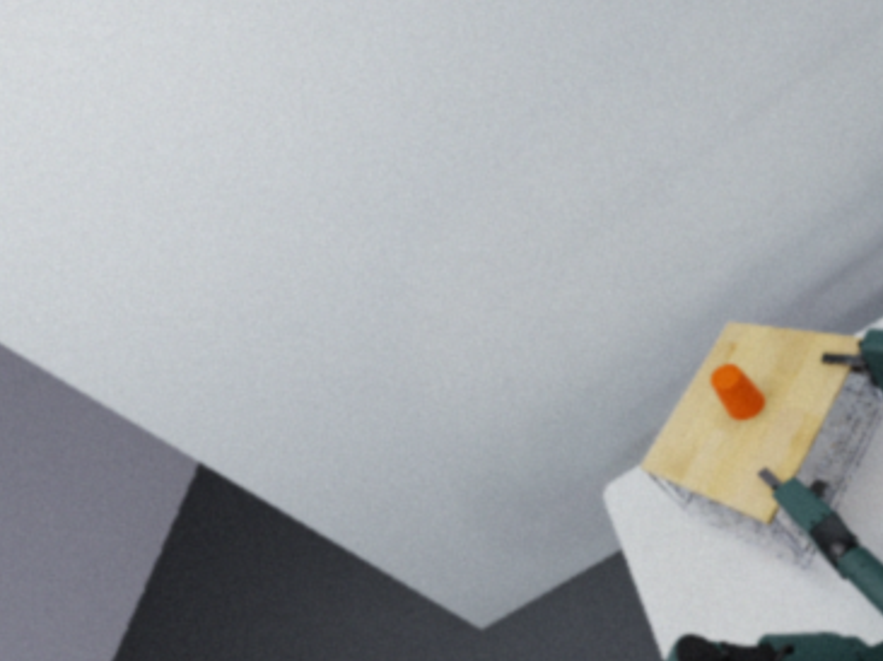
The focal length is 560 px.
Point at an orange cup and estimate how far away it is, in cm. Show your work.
Location: (727, 382)
Endpoints: (714, 372), (756, 414)
Size in pixels = sqrt((756 - 714)^2 + (414 - 372)^2) = 59 px
Actual size: about 10.0 cm
Depth = focal length * actual size / size in pixels = 560 * 10.0 / 59 = 94.9 cm
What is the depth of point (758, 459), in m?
0.920
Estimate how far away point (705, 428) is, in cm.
102.6
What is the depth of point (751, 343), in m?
1.087
